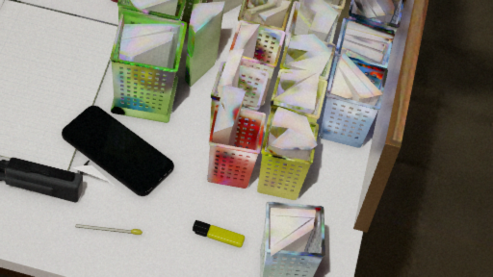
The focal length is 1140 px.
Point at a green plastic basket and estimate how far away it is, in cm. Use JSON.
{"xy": [163, 112], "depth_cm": 169.2}
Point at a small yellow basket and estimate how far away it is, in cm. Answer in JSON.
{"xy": [288, 161], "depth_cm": 157.2}
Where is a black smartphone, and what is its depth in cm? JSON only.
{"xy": [94, 138], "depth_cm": 165.9}
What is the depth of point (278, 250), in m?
1.465
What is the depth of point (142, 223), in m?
1.598
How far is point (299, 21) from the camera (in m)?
1.744
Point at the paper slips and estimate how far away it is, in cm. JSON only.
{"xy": [285, 130], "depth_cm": 158.3}
